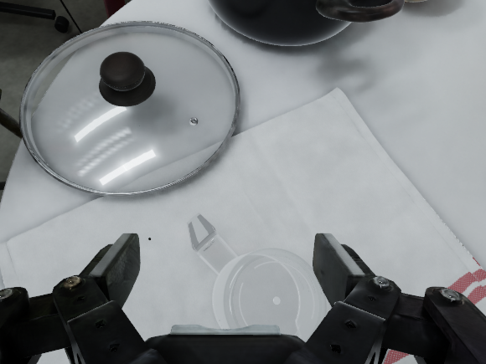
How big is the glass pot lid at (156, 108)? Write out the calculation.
Actual size ≈ 24.5 cm
Edges: (19, 108), (240, 108)
Apparent size = 240 − 19 = 221 px
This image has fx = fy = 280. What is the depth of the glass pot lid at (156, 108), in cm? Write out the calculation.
Distance = focal length × actual size ÷ apparent size = 280 × 24.5 ÷ 221 = 31.0 cm
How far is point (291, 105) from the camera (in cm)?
34.8
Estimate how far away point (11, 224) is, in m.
0.277
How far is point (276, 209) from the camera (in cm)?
29.2
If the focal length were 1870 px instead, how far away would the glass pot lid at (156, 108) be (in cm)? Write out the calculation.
Distance = focal length × actual size ÷ apparent size = 1870 × 24.5 ÷ 221 = 207.3 cm
